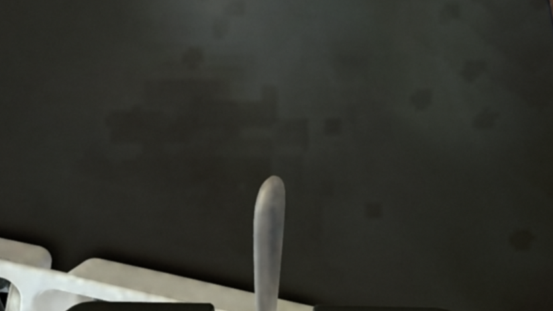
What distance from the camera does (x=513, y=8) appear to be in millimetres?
183

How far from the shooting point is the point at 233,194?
202mm

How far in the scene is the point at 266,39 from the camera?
183 millimetres

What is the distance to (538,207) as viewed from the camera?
0.687 feet

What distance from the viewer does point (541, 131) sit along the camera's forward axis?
19.9 centimetres

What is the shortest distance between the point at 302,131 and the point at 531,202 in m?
0.135

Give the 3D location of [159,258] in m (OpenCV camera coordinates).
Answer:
(-0.067, 0.059, 0.211)

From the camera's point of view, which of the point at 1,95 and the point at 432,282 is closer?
the point at 1,95

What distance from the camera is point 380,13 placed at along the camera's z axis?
0.182 meters

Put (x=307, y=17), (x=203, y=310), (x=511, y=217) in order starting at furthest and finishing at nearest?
(x=511, y=217)
(x=307, y=17)
(x=203, y=310)

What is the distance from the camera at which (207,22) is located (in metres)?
0.181

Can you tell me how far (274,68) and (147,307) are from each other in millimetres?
154

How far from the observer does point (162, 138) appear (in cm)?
19.4

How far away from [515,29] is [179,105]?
0.172 m

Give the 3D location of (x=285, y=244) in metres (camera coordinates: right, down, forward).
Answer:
(0.005, 0.051, 0.211)

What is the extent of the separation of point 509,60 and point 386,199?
0.305 feet

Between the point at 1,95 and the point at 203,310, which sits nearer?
the point at 203,310
